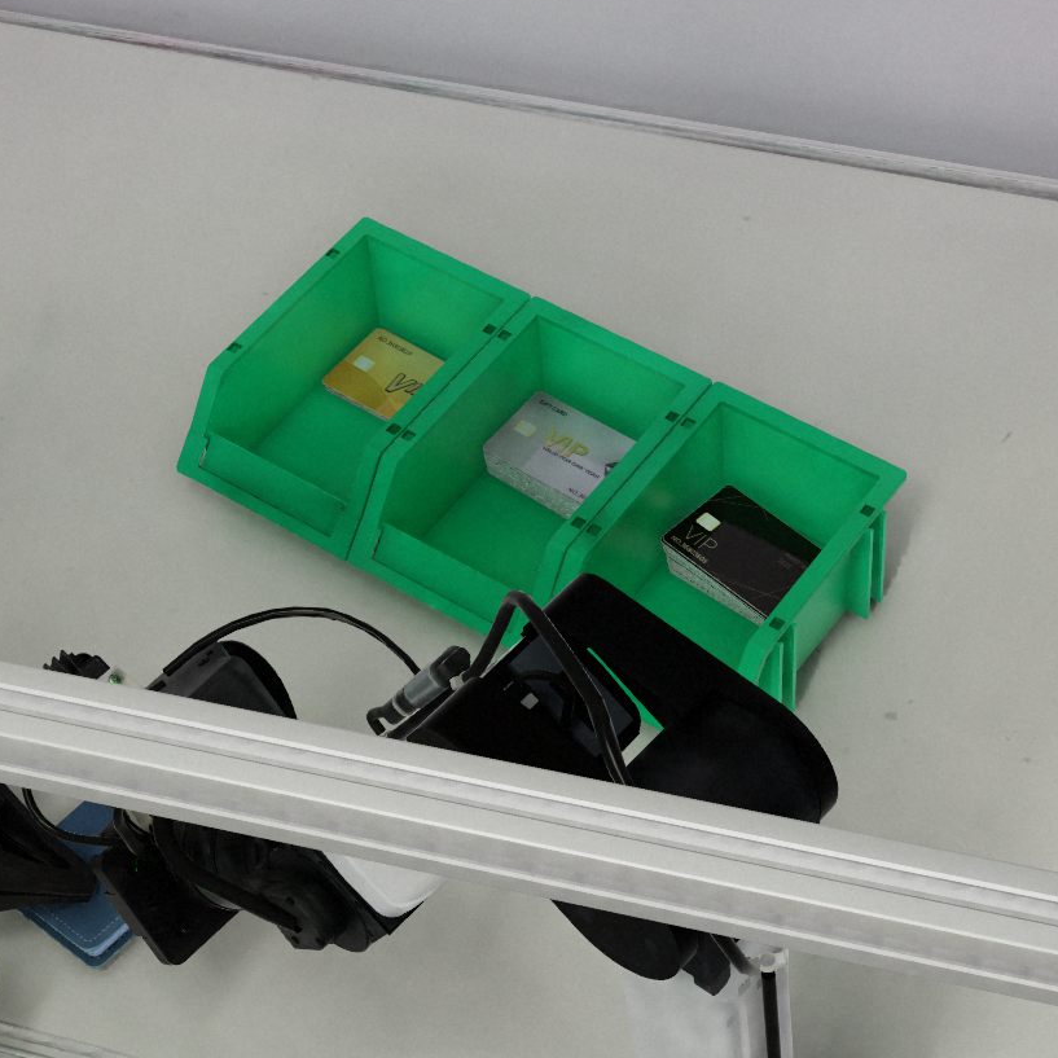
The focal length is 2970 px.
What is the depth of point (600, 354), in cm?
164.7
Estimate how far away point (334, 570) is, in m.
1.648
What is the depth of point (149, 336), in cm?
178.2
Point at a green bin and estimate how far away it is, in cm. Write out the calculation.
Position in the image: (453, 535)
Opposite edges: (413, 598), (612, 332)
Apparent size = √((612 − 413)² + (598 − 332)²) = 332 px
Real size ≈ 18.7 cm
Distance = focal length × real size / apparent size = 2970 × 18.7 / 332 = 167.3 cm
